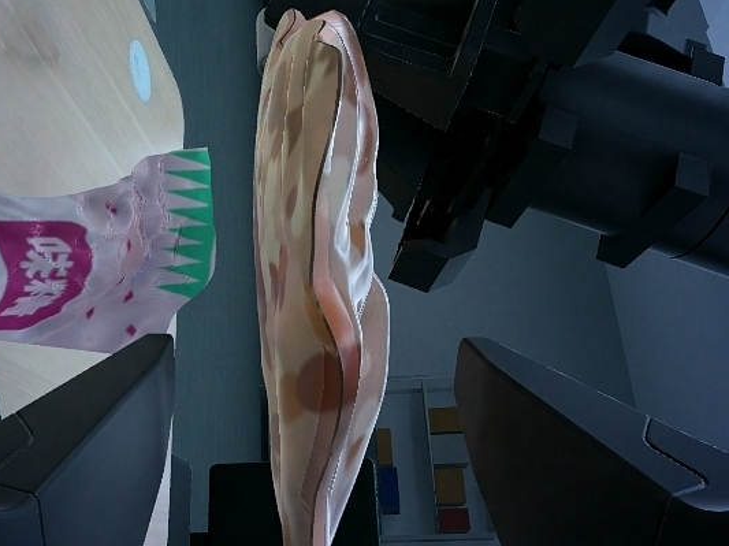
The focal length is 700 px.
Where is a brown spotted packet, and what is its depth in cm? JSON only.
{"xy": [309, 96], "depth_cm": 8.8}
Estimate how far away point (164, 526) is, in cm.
86.3
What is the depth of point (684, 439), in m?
0.07
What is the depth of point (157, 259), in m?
0.35
